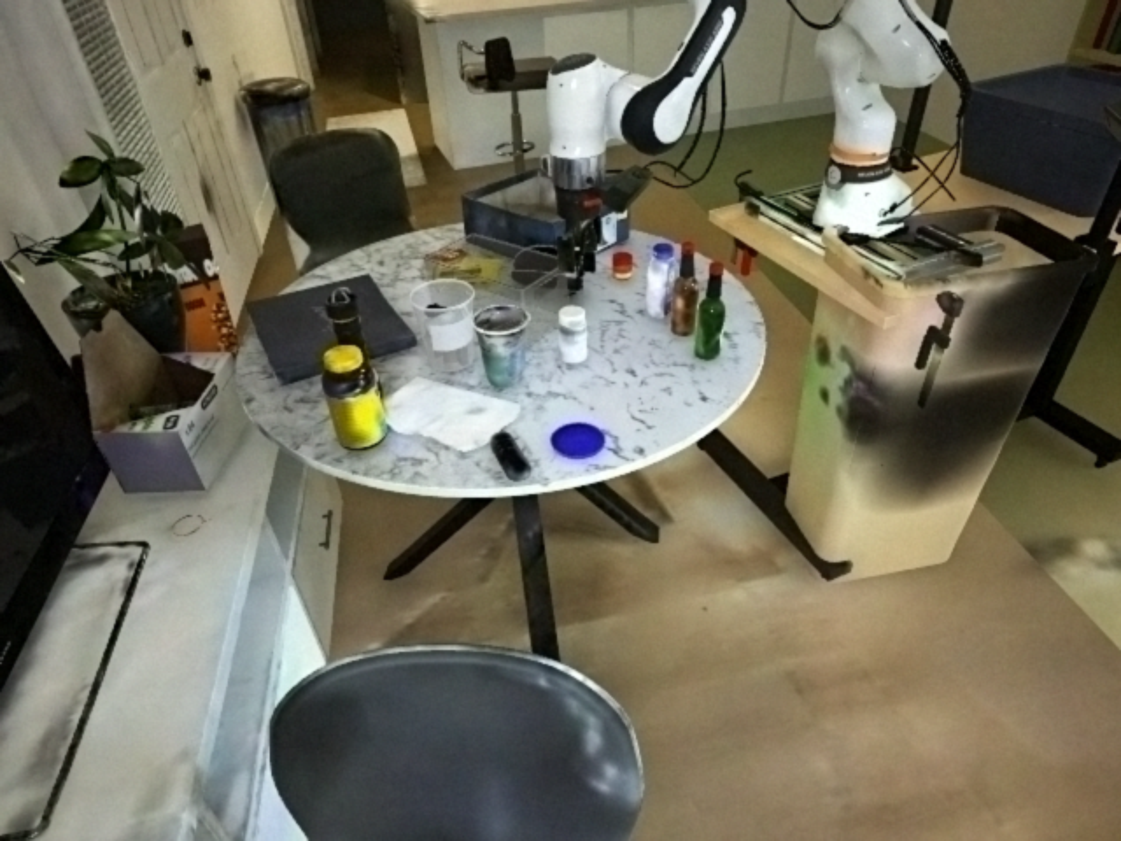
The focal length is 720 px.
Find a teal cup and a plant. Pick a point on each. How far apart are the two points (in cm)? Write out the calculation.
Teal cup: at (503, 353), depth ≈ 121.7 cm
Plant: at (169, 328), depth ≈ 140.6 cm
Difference across the image ≈ 67.1 cm
Depth difference = 140.6 - 121.7 = 18.9 cm
Total distance = √(difference across the image² + depth difference²) = √(67.1² + 18.9²) = 69.7 cm
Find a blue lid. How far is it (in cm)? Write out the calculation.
Position in the image: (584, 445)
Edges: (549, 440), (605, 440)
Apparent size = 605 - 549 = 56 px
True size ≈ 8.9 cm
Distance from the camera = focal length × true size / apparent size = 720 × 8.9 / 56 = 114.4 cm
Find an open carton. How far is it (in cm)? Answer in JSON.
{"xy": [132, 368], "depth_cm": 131.9}
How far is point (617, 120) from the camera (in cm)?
106.7
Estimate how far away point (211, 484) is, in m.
1.317
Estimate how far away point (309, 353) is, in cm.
133.7
